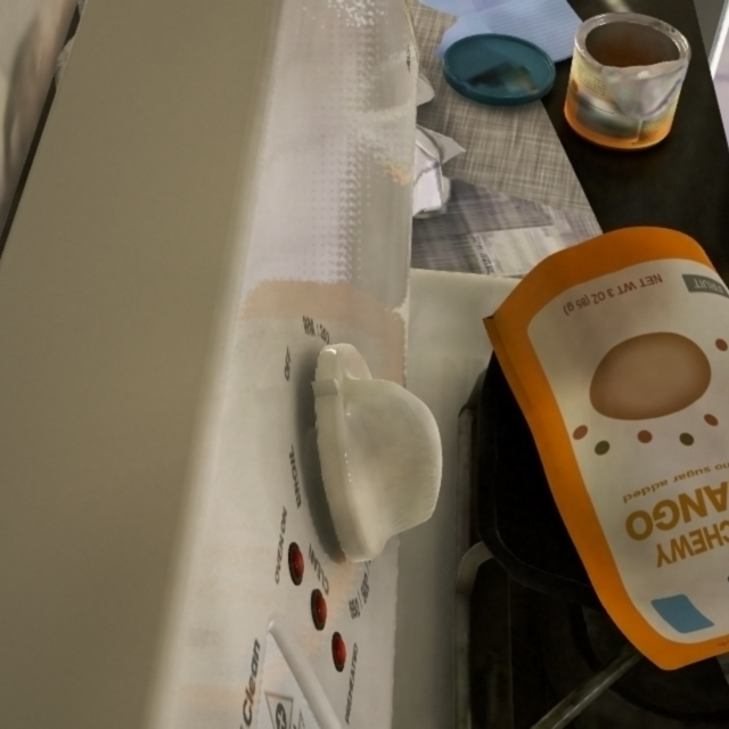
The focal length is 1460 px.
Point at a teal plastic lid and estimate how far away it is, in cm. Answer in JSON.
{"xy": [523, 70], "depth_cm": 112.2}
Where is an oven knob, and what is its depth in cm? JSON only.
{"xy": [369, 426], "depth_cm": 33.7}
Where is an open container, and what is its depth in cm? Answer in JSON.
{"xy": [630, 105], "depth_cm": 103.6}
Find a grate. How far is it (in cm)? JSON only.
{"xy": [461, 666], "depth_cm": 55.5}
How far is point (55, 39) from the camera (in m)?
1.124
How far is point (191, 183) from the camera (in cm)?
32.6
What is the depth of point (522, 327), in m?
0.586
